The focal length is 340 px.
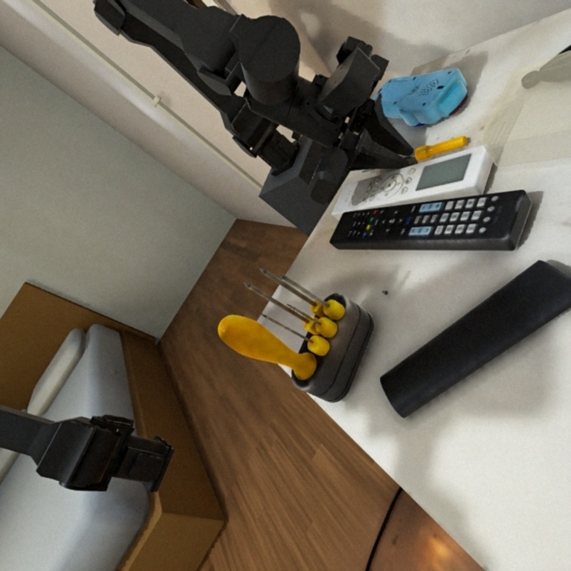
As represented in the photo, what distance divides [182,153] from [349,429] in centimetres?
211.0

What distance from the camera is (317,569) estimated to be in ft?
3.288

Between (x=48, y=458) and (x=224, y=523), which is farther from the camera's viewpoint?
(x=224, y=523)

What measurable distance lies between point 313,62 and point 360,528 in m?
1.203

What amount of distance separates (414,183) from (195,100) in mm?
1022

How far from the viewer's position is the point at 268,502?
125.7 cm

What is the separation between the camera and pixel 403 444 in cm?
26.5

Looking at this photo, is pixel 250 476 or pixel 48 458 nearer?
pixel 48 458

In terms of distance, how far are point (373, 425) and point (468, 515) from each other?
0.296 ft

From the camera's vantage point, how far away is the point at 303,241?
2019 mm

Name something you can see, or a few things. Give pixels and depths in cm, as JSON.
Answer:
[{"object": "blue toy phone", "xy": [445, 91], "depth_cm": 39.7}, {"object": "black elongated bar", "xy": [447, 352], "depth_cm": 25.9}, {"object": "large yellow screwdriver", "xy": [274, 349], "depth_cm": 28.1}, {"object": "black tv remote", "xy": [455, 229], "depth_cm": 30.2}]

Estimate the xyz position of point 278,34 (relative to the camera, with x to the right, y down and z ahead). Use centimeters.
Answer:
(-0.6, -22.7, 30.8)

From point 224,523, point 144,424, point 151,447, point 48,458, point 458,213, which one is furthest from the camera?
point 144,424

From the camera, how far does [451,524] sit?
0.714 ft

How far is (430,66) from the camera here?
50.1 centimetres

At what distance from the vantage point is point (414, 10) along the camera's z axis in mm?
511

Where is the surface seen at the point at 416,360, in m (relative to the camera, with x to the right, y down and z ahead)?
(0.106, 0.060, 0.275)

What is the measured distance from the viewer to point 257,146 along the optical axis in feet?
2.306
